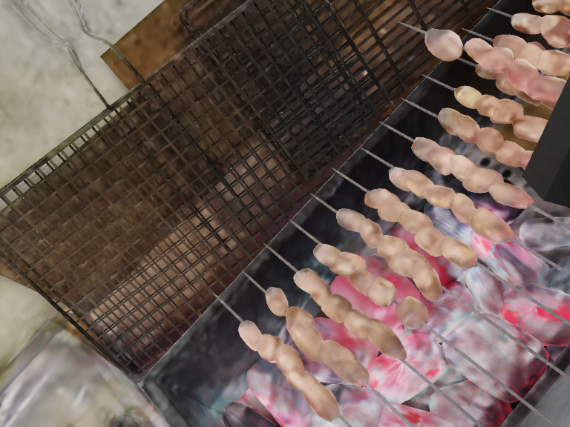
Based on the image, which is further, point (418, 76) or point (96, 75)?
point (418, 76)

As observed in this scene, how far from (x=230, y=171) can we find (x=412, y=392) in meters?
0.320

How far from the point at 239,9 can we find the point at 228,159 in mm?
258

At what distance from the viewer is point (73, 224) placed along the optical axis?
0.640m

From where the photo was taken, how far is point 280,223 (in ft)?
2.452

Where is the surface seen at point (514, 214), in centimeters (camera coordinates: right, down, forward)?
(16.7, 0.1, 46.3)

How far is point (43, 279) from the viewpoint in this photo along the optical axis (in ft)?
2.166

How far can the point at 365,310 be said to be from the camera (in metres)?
0.446

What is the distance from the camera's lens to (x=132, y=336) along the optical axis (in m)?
0.746

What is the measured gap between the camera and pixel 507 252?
428 mm

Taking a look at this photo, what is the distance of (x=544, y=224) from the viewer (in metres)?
0.451

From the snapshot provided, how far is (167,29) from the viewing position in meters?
0.701

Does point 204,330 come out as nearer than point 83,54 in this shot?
Yes

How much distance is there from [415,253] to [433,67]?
46.4 centimetres

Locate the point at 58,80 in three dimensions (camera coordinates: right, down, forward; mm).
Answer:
(-232, -136, 652)

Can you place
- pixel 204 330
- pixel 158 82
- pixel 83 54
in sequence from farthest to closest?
pixel 83 54 → pixel 158 82 → pixel 204 330

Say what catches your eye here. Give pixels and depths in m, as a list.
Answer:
- meat skewer (487, 57): 0.352 m
- wire grill basket (136, 88): 0.609 m

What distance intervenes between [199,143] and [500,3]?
17.04 inches
